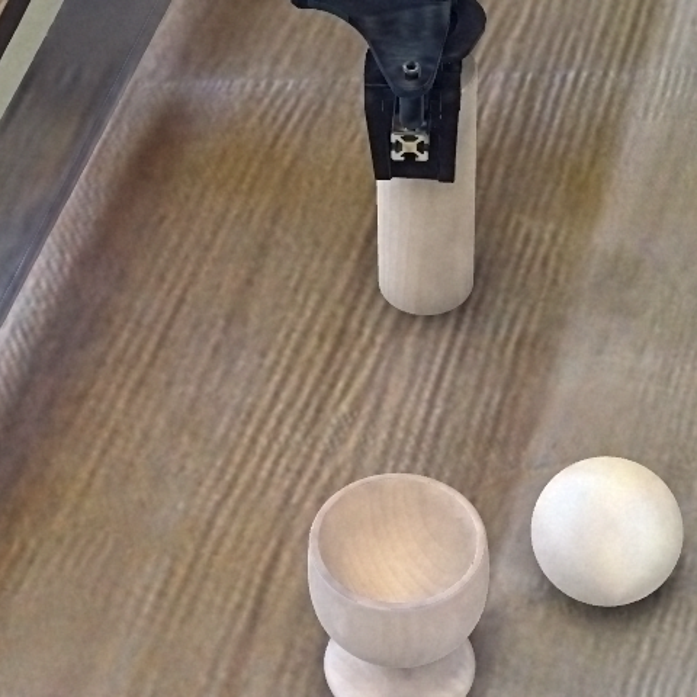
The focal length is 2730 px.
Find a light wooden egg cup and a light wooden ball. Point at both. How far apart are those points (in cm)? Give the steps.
Light wooden egg cup: at (384, 553), depth ~ 75.4 cm
Light wooden ball: at (626, 542), depth ~ 74.9 cm
Gap across the image ~ 6.6 cm
Depth gap = 75.4 - 74.9 = 0.5 cm
Total distance = sqrt(gap across the image**2 + depth gap**2) = sqrt(6.6**2 + 0.5**2) = 6.6 cm
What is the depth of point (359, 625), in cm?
71.9
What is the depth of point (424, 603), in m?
0.711
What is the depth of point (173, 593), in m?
0.794
